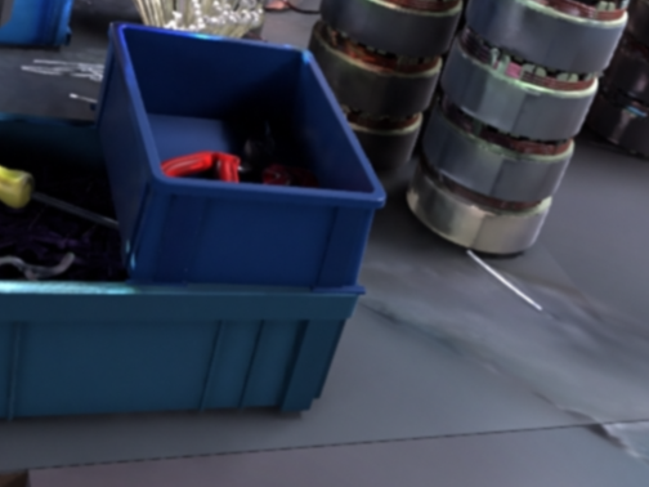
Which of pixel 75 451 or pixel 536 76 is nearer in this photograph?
pixel 75 451

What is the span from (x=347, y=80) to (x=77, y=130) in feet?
0.890

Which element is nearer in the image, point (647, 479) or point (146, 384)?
point (146, 384)

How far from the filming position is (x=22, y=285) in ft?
1.691

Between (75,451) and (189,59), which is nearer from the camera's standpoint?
(75,451)

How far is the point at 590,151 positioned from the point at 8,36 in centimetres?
60.7

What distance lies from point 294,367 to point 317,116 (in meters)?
0.169

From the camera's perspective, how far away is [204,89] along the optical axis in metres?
0.692

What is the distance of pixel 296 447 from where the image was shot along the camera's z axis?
23.88 inches

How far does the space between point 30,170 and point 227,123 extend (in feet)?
0.446

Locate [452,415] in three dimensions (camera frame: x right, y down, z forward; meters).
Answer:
(0.085, 0.114, 0.666)

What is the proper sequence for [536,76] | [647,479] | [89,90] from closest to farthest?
[647,479] → [536,76] → [89,90]

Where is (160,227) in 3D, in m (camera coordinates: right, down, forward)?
(-0.085, -0.008, 0.526)

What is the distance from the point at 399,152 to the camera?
35.80 inches

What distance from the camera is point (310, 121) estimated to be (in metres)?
0.676

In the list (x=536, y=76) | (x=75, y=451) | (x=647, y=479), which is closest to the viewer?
(x=75, y=451)

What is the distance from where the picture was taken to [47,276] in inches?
21.86

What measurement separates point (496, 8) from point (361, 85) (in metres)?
0.155

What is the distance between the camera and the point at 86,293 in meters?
0.524

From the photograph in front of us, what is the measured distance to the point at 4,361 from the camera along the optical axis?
1.783 ft

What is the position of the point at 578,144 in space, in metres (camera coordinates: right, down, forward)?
(0.280, -0.109, 1.094)

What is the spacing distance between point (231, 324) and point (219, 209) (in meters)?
0.078

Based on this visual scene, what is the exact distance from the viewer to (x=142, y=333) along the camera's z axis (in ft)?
1.837
